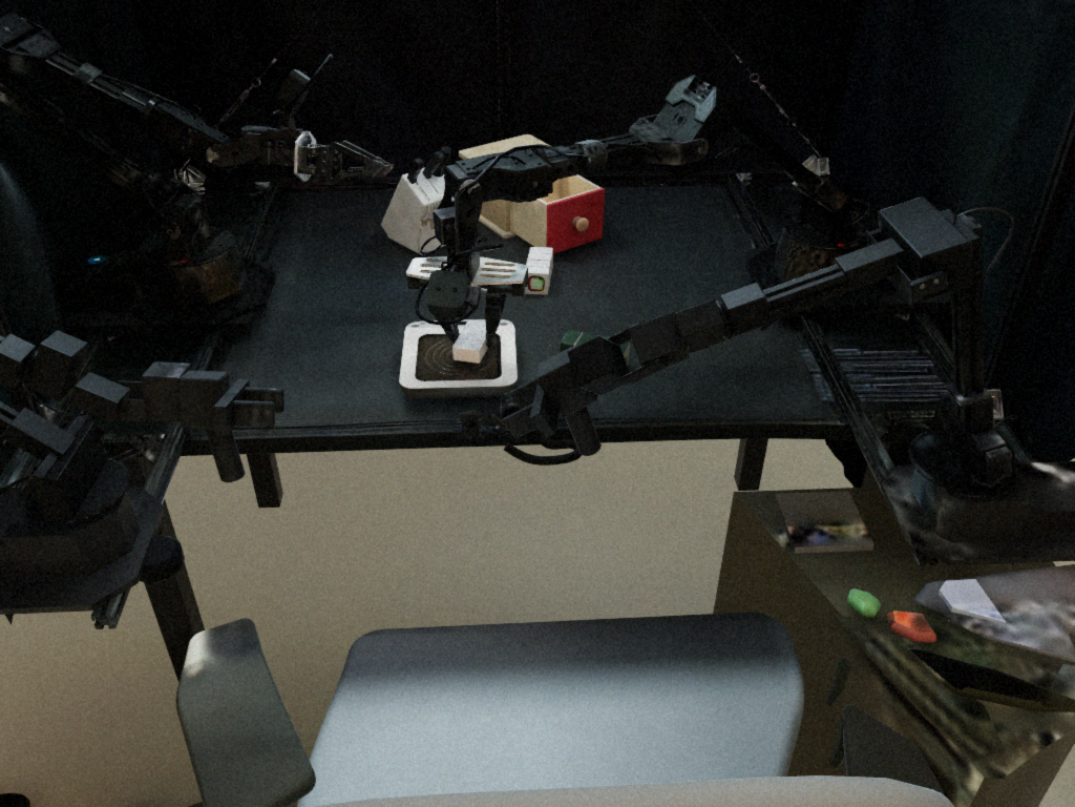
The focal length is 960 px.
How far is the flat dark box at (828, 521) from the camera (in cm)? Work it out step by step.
Actual size ≈ 11.2 cm
Endpoints: (783, 523), (862, 520)
Size in pixels = sqrt((862 - 783)^2 + (523 - 520)^2) = 79 px
Depth = focal length * actual size / size in pixels = 960 * 11.2 / 79 = 136.1 cm
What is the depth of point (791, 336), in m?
1.39
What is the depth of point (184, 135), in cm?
129.9
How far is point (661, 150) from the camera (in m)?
1.19
